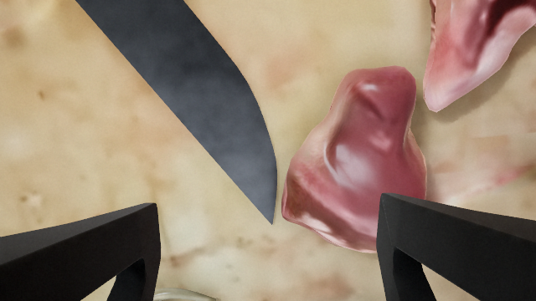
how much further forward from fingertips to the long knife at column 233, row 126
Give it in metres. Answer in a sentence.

To be level with the long knife at column 233, row 126, the gripper must still advance 0.076 m.

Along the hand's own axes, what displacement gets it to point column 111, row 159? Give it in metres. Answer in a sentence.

Measured from the fingertips in the gripper's frame, point column 111, row 159 lies 0.061 m to the left, 0.016 m down and 0.079 m forward.

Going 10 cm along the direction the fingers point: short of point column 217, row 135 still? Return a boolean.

False

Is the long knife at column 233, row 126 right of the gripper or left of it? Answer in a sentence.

From the hand's current position, the long knife at column 233, row 126 is to the left.

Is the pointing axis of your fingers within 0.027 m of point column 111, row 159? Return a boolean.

False

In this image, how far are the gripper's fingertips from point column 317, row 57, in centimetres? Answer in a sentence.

Point column 317, row 57 sits 8.4 cm from the gripper's fingertips.

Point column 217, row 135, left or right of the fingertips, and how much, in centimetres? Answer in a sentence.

Seen from the wrist camera, point column 217, row 135 is offset from the fingertips by 1.9 cm to the left.

